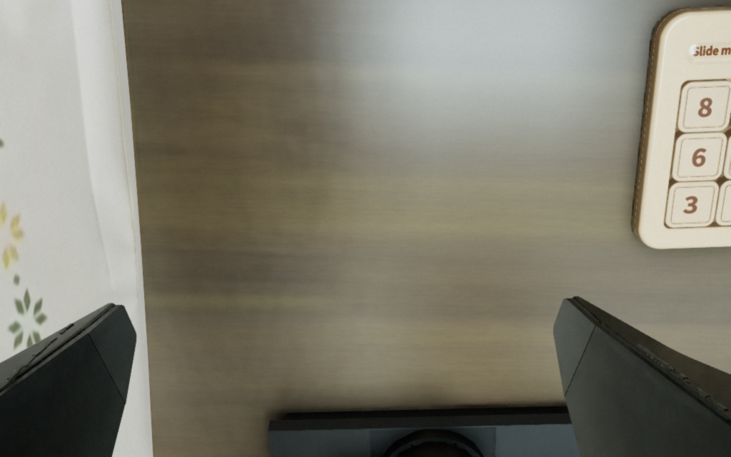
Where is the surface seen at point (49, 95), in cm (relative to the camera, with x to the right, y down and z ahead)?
(-14.7, -6.2, 36.2)

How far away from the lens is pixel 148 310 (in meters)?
0.484

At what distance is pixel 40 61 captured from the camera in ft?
1.160

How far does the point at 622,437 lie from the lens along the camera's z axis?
11.8 centimetres

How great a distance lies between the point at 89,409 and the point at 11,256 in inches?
8.97

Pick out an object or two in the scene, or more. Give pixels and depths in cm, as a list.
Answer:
- beige puzzle tray (707, 49): 40.4 cm

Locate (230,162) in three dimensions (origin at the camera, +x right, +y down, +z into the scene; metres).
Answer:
(-0.077, -0.038, 0.444)

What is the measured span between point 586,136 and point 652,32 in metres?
0.064

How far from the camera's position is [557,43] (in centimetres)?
41.6

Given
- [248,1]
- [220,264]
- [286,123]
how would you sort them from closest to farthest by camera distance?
[248,1] < [286,123] < [220,264]

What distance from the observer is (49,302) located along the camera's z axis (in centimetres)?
35.7

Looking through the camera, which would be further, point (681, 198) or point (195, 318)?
point (195, 318)

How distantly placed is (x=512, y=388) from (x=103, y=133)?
0.297 meters

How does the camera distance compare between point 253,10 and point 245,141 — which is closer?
point 253,10

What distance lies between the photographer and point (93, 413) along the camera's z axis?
13.0 cm

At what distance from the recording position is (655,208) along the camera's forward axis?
1.449 feet

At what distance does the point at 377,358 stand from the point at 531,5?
0.765 ft

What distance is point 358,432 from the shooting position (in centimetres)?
49.0
